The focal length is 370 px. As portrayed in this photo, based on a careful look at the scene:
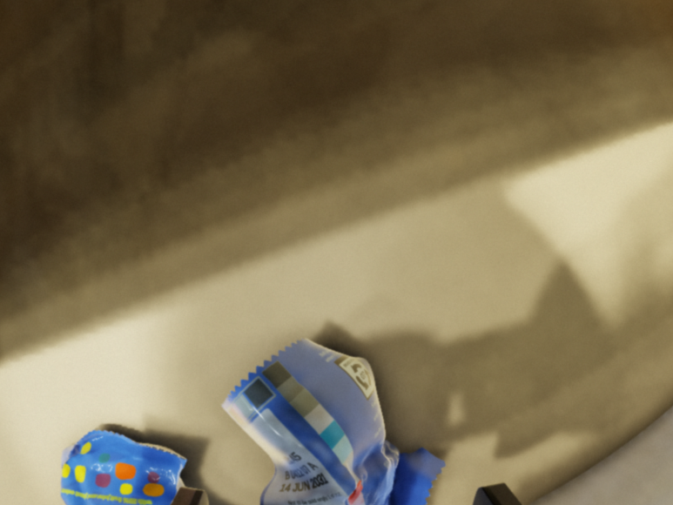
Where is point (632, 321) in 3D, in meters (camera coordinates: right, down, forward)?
(0.117, 0.028, 0.111)

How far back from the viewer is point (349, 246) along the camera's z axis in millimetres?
112

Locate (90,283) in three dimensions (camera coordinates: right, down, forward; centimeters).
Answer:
(-8.8, 1.1, 11.2)

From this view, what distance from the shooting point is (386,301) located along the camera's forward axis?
0.366 ft

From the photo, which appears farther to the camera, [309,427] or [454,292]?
[454,292]

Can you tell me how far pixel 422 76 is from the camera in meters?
0.112

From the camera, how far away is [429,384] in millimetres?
111

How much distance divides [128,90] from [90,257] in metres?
0.062

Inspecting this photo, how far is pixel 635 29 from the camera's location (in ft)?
0.370

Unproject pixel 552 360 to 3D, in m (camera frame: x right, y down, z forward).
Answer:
(0.076, 0.038, 0.111)

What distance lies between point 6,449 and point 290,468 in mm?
158

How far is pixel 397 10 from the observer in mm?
112

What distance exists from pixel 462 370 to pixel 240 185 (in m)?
0.093

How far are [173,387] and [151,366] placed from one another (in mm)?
10

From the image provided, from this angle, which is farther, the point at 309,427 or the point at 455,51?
the point at 455,51

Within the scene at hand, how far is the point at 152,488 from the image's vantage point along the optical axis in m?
0.101

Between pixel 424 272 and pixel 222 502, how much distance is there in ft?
0.364

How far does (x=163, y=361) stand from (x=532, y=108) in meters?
0.156

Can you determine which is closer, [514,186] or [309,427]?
[309,427]

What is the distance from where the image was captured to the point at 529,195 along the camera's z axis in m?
0.112

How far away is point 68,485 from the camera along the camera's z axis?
0.311 ft
